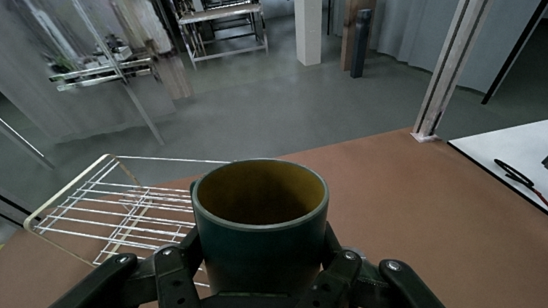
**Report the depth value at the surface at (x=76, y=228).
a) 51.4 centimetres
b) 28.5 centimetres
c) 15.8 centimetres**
a)

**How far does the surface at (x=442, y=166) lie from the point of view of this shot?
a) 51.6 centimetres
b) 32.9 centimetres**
a)

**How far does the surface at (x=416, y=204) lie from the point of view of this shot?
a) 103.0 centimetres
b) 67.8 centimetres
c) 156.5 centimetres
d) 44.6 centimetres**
d)

